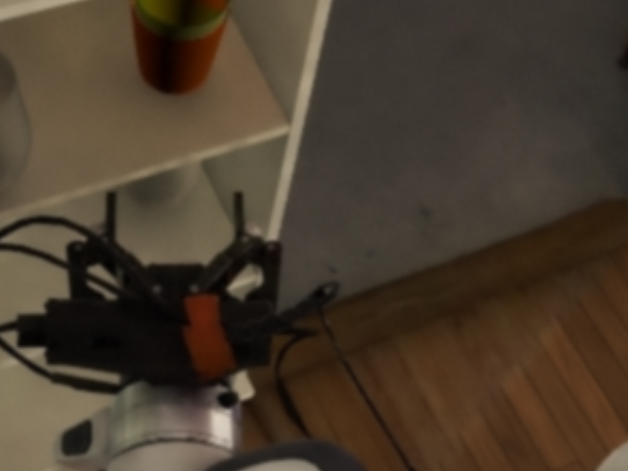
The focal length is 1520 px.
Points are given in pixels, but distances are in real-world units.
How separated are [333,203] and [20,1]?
6.260ft

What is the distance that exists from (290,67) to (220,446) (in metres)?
0.352

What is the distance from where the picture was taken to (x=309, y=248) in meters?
2.778

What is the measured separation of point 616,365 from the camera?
2742mm

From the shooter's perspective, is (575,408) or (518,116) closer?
(575,408)

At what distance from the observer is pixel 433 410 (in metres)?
2.643

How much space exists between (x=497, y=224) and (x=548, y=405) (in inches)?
14.86

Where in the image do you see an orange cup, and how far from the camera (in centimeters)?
[175,75], 121.3 centimeters

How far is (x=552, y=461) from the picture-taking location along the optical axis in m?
2.620

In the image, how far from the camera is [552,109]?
3.032 meters

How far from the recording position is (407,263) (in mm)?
2793

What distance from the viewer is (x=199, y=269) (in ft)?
3.548

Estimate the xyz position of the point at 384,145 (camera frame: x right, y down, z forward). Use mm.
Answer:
(135, -172, 2923)

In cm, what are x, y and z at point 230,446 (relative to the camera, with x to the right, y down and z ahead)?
(-5.3, 13.6, 99.2)

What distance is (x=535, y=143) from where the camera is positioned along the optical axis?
9.780 ft

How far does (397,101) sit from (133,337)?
81.62 inches
